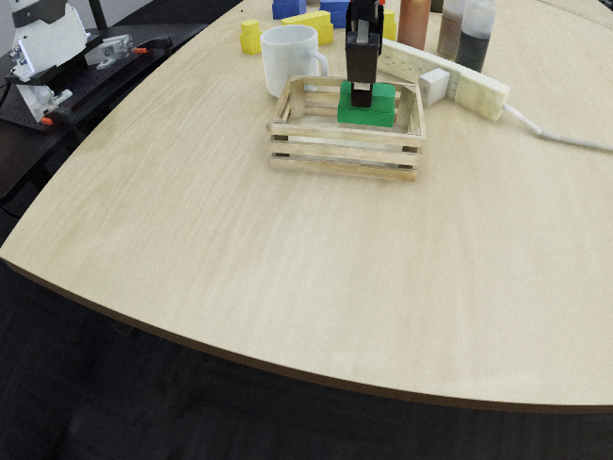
Give the 3D distance separating the wooden crate at (304, 150) and the white power strip at (463, 79).
1. 0.260 m
2. 1.139 m
3. 0.544 m
1. 0.260 m
Could you figure out which of the green toy brick at (386, 108) and the white power strip at (463, 79) is farther away?
1. the white power strip
2. the green toy brick
1. the white power strip
What's the z-distance of the wooden crate at (304, 150) from the camera?
1. 0.362 m
2. 0.230 m
1. 0.362 m
Distance of the point at (470, 33) from the lens?
1. 0.429 m
2. 0.795 m
1. 0.429 m
In three-dimensional space, how far apart are the bottle at (480, 17) and the green toy brick at (386, 108)?
1. 0.151 m
2. 0.238 m
3. 0.375 m
2. 0.238 m
Are the camera and the point at (541, 150) separated by more than 0.23 m?
1. Yes
2. No
1. Yes
Could you estimate how far the bottle at (480, 17) is from the camera?
1. 0.401 m
2. 0.583 m
1. 0.401 m
Can you see whether the point at (609, 45) or the point at (233, 306) is farther from the camera?
1. the point at (233, 306)
2. the point at (609, 45)
2. the point at (609, 45)
